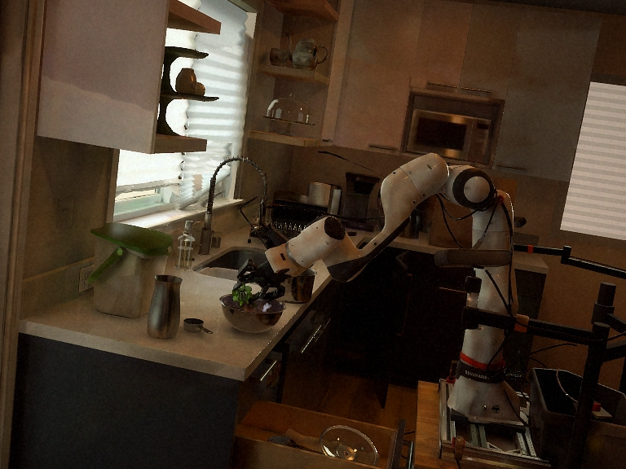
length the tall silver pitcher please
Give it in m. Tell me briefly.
Probably 0.17 metres.
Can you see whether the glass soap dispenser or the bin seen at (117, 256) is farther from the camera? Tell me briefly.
Looks like the glass soap dispenser.
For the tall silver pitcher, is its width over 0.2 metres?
Nope
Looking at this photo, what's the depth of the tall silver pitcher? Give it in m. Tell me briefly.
Roughly 1.81 metres.
